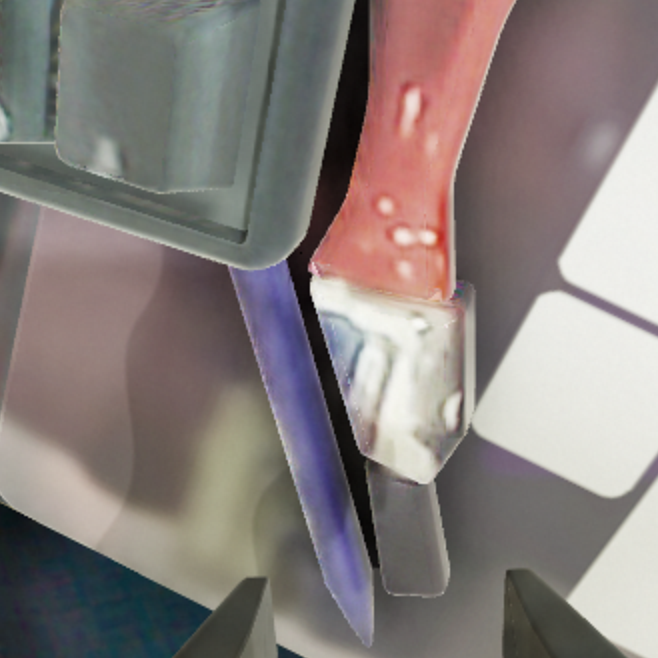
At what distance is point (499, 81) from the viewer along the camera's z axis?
12.4cm

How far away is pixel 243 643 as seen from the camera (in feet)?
0.293

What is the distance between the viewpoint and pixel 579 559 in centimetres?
15.5

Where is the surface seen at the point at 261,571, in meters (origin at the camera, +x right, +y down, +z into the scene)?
(-0.012, 0.045, 0.178)

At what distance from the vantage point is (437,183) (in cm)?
12.1

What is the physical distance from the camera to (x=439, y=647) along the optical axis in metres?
0.173

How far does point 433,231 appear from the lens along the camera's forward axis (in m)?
0.124

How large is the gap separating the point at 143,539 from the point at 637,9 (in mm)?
127

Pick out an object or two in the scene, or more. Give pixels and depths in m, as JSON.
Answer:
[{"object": "blue pen", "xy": [347, 579], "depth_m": 0.160}]

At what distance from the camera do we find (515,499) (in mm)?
153

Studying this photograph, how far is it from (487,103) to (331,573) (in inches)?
3.18

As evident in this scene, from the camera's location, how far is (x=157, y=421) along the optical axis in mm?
169

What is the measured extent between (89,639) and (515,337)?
4.51 inches

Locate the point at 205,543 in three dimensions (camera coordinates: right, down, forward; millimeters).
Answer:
(-23, 40, 179)
